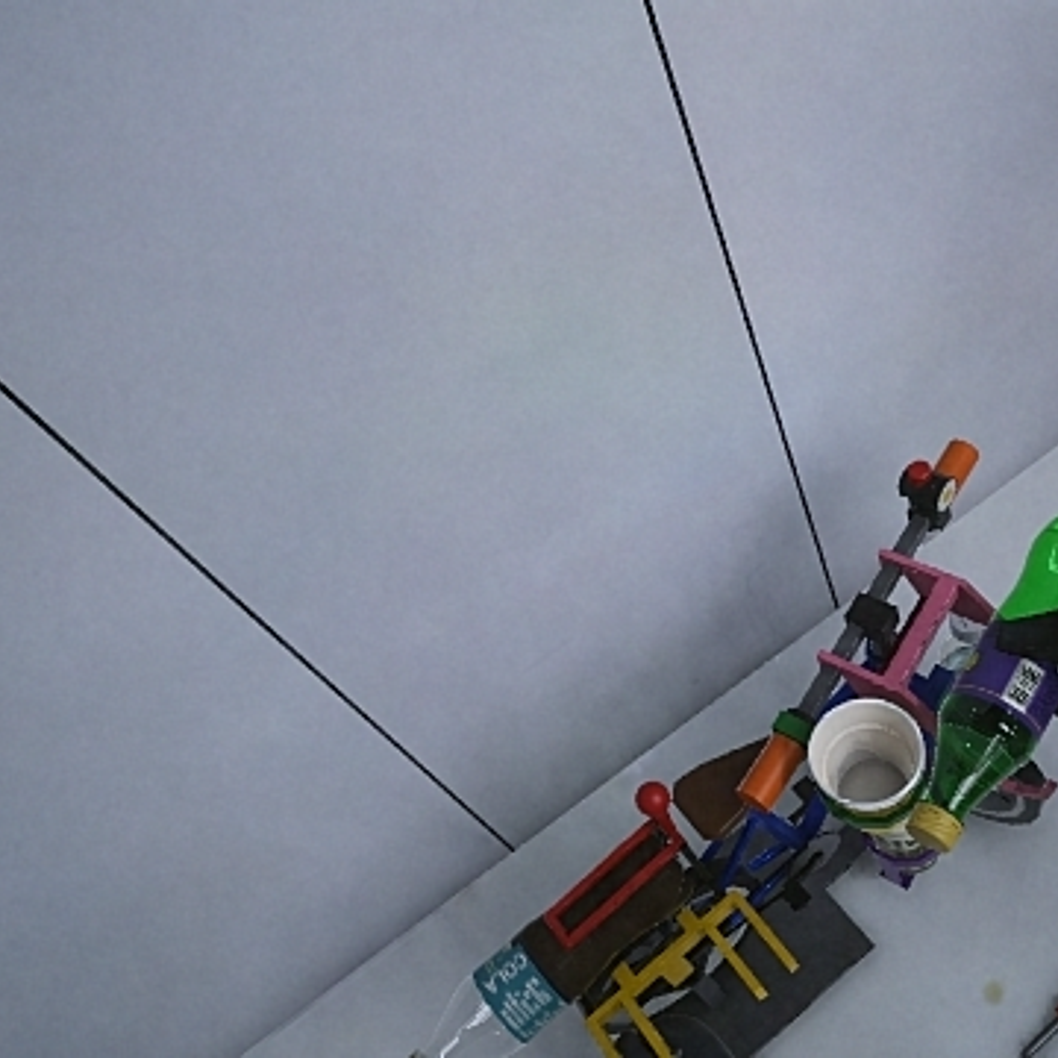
* **which nearer the cradle vs the green soda bottle at (980, 739):** The green soda bottle
